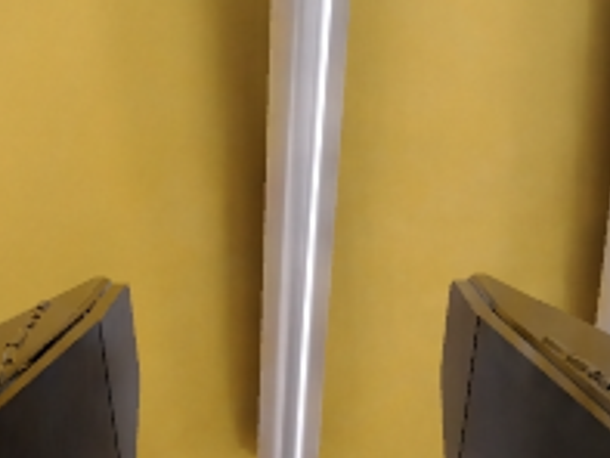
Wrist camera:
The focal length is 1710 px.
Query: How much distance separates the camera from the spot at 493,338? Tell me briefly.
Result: From where the picture was taken, the spot at 493,338 is about 99 millimeters away.
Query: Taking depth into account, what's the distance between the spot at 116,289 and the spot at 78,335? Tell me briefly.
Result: distance from the spot at 116,289 to the spot at 78,335 is roughly 21 millimeters
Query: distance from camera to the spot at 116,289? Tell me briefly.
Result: Seen from the camera, the spot at 116,289 lies at a depth of 119 millimeters.
